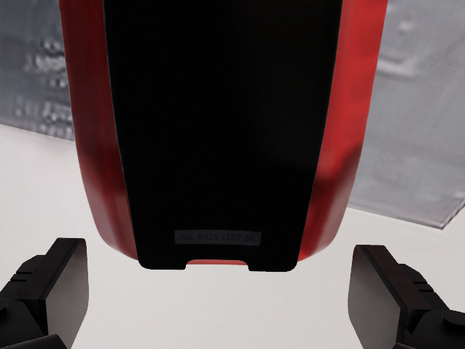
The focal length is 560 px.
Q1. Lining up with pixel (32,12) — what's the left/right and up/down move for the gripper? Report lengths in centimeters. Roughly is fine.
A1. 7 to the left, 7 up

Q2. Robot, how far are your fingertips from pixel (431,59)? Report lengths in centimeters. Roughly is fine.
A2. 15

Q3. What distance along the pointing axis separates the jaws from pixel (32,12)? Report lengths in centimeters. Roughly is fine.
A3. 9

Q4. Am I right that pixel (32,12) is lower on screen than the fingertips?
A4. no

